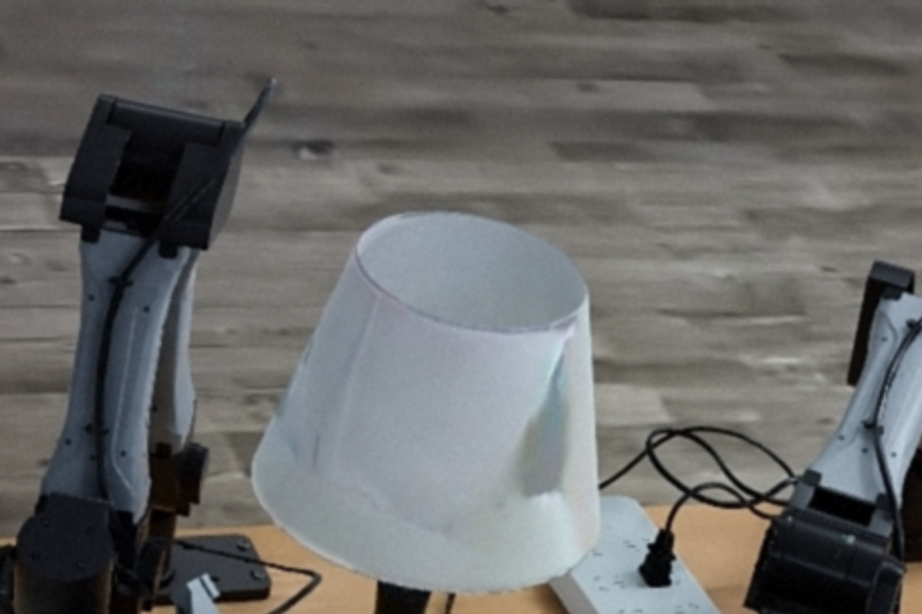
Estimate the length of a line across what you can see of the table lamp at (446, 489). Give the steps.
Actual size ≈ 21.0 cm
Edge pixels: (258, 500), (596, 482)
Size in the image = √((596 - 258)² + (500 - 482)²) = 338 px
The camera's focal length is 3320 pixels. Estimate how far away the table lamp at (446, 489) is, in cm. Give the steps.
Depth = focal length × actual size / size in the image = 3320 × 21.0 / 338 = 206.3 cm
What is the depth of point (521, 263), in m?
2.090
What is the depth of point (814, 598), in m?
2.016
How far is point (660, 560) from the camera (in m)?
2.371
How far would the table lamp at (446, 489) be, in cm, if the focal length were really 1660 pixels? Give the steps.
Depth = focal length × actual size / size in the image = 1660 × 21.0 / 338 = 103.1 cm
